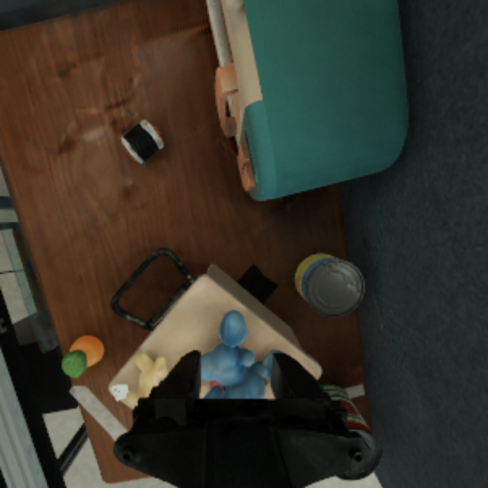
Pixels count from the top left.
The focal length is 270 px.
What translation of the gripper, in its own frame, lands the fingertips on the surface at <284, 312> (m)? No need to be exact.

0.07 m right, 0.03 m down, 0.18 m forward

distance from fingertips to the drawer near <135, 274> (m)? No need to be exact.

0.18 m

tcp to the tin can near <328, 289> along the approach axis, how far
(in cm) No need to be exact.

13 cm

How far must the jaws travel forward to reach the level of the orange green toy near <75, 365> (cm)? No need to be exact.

13 cm

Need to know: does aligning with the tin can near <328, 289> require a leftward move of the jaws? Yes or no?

No

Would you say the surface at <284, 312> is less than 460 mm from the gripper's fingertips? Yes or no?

Yes

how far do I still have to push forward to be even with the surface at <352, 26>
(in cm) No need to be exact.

3 cm

